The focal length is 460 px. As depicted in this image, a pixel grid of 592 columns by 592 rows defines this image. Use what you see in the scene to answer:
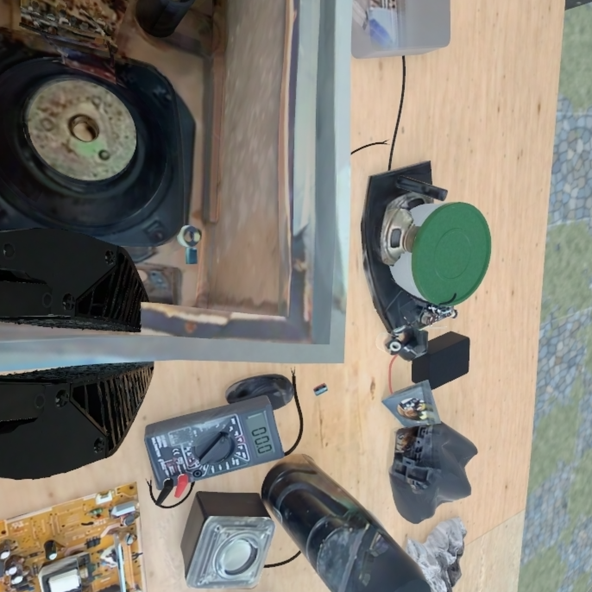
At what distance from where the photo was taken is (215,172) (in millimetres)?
349

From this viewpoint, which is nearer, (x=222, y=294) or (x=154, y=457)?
(x=222, y=294)

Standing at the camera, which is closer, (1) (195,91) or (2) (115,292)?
(2) (115,292)

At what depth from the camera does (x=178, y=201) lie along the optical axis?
33.7cm

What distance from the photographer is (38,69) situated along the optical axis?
28.1cm

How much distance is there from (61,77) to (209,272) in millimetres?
152

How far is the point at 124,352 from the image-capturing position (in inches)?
6.11

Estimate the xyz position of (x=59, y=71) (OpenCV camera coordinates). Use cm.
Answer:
(-14.3, -13.6, 28.4)

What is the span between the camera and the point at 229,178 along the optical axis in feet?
1.066

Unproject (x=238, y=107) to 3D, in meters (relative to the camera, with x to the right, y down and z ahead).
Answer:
(-0.039, -0.128, 0.316)

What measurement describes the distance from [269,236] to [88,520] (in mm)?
351

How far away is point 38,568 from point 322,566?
0.254 m

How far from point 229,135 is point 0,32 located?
0.483 ft

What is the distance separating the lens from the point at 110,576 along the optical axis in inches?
18.06

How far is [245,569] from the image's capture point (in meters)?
0.458

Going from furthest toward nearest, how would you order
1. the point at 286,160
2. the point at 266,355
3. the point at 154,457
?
the point at 154,457 > the point at 286,160 > the point at 266,355

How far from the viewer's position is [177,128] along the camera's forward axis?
1.105 ft
